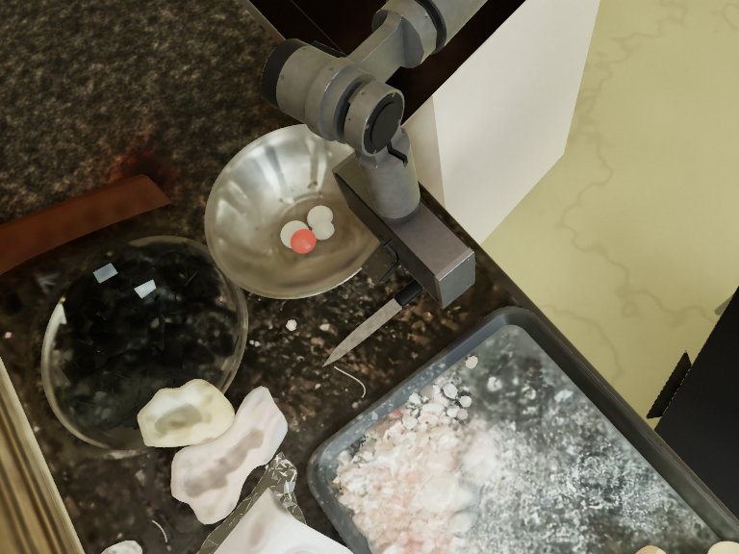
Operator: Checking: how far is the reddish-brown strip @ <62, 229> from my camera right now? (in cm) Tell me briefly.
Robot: Roughly 84.4 cm from the viewpoint.
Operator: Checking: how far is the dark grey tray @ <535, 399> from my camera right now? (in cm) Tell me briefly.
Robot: Roughly 65.2 cm from the viewpoint.
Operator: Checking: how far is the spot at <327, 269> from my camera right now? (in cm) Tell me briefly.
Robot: Roughly 73.3 cm from the viewpoint.
